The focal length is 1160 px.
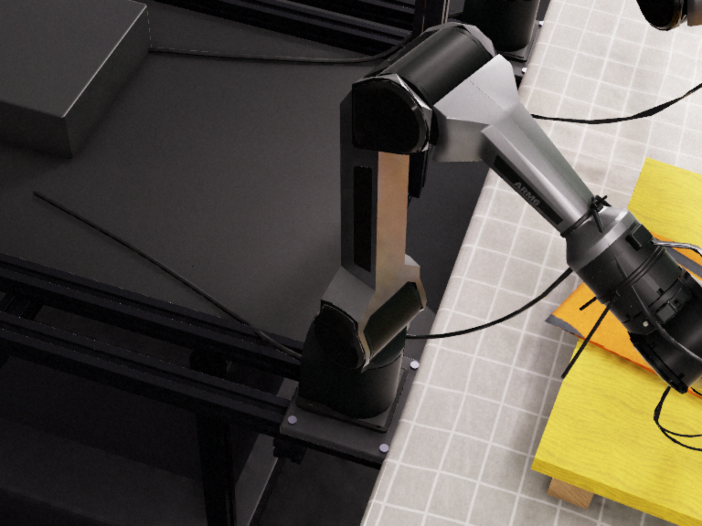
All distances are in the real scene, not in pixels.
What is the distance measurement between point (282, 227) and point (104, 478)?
1.727 feet

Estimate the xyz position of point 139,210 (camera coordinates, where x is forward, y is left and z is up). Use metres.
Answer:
(1.352, 0.246, 0.061)

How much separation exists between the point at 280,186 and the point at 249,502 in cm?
49.1

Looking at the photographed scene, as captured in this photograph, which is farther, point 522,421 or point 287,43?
point 287,43

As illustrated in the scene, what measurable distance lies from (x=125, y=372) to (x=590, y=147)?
2.019 ft

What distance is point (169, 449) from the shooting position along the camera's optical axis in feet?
5.244

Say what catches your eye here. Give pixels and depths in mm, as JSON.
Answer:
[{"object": "wire", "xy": [384, 53], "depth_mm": 1533}]

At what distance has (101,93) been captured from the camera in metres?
1.427

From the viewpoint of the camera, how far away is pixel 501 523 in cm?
106.4

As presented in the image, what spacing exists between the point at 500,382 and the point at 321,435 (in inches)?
7.49

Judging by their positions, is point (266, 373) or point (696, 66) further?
point (266, 373)

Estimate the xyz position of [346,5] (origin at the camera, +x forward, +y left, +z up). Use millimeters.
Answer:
(1608, 6, 358)

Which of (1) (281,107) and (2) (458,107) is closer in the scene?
(2) (458,107)

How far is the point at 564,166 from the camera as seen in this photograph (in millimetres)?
802

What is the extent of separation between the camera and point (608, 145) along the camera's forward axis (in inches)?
55.06

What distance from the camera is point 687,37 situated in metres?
1.541

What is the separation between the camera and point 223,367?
129.8 centimetres

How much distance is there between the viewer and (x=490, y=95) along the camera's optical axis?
31.64 inches
